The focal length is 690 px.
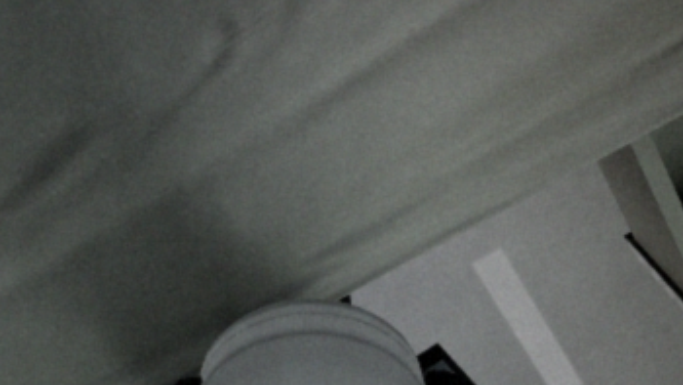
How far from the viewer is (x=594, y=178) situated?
1094 mm

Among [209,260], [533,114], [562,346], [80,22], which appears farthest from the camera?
[562,346]

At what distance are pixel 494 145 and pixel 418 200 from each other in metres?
0.038

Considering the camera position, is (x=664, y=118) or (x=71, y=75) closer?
(x=71, y=75)

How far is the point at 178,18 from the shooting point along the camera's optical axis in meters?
0.255

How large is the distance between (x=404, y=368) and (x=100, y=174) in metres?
0.219

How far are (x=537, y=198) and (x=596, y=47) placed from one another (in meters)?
0.864

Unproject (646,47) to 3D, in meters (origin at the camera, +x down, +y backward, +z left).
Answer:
(-0.055, -0.269, -0.115)

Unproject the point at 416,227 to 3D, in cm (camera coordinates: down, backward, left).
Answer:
(1.5, -29.7, -3.2)

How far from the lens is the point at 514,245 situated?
1137 millimetres

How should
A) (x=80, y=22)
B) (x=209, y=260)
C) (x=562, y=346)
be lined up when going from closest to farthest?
(x=80, y=22) → (x=209, y=260) → (x=562, y=346)

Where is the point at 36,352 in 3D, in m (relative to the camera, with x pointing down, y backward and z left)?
(0.074, -0.314, 0.141)

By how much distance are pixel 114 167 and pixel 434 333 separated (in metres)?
0.989

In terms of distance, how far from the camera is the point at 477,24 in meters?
0.262

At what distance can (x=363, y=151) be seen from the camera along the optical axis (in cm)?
28.1

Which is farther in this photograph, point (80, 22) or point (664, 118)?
point (664, 118)

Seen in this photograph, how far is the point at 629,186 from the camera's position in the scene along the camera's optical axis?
1.339 feet

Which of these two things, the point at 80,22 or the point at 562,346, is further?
the point at 562,346

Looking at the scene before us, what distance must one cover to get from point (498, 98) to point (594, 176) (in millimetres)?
881

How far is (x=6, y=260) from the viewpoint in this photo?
294 millimetres

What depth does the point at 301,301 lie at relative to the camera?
0.094m

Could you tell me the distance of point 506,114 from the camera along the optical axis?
0.277 metres

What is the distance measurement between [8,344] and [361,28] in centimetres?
21.4
